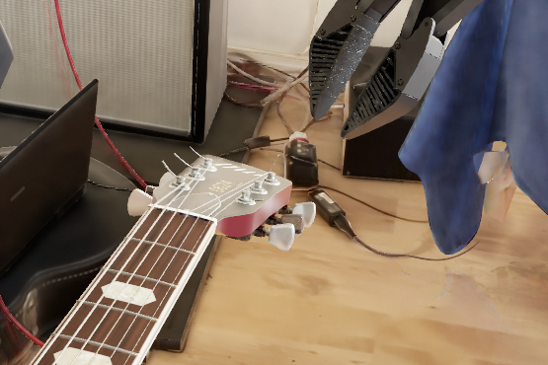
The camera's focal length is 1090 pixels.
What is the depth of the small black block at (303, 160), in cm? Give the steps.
True span ≈ 7.1 cm
Edges: (284, 160), (317, 160)
Span in the image = 317 − 284 = 33 px
Distance = focal length × true span ÷ span in the image = 1090 × 7.1 ÷ 33 = 234.5 cm
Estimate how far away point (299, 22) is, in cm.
253.2
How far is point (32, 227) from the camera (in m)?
1.764
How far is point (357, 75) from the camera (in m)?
2.342
